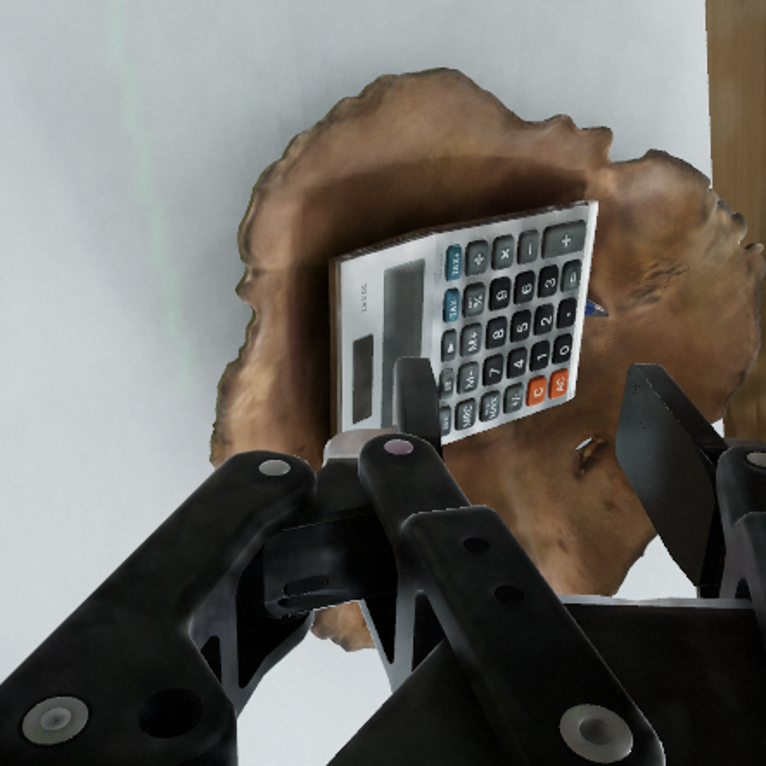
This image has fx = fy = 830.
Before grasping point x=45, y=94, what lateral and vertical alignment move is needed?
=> 13.7 cm to the left and 5.0 cm up, then it's aligned.
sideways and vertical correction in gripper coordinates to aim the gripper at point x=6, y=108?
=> In the gripper's frame, pointing the fingers straight at point x=6, y=108 calls for a shift of 14.7 cm to the left and 4.7 cm up.
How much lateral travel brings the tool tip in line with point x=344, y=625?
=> 4.4 cm to the left to line up with point x=344, y=625.
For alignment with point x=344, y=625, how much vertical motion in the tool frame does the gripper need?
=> About 15.5 cm down.
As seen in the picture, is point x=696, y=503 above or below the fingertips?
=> In the picture, point x=696, y=503 is below the fingertips.
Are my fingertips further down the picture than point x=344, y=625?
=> No.
